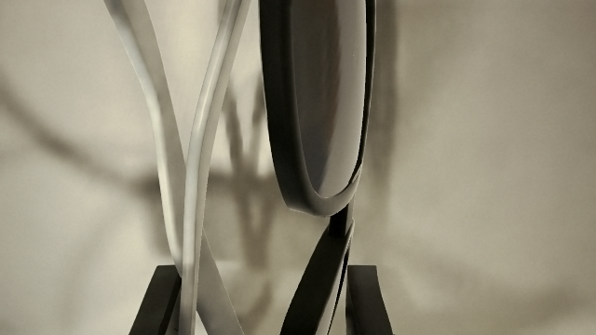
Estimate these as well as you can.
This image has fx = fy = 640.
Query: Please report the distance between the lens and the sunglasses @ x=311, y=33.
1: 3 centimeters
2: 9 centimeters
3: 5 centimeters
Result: 2: 9 centimeters
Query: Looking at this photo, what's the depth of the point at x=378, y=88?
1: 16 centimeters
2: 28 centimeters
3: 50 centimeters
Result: 1: 16 centimeters
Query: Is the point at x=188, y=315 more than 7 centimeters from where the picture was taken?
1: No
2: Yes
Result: 2: Yes
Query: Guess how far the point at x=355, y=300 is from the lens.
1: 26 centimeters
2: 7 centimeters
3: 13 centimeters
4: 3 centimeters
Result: 3: 13 centimeters
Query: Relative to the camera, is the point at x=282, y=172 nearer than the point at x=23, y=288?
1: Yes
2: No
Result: 1: Yes
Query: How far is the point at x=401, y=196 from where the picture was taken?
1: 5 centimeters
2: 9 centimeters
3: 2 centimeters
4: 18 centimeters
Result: 4: 18 centimeters
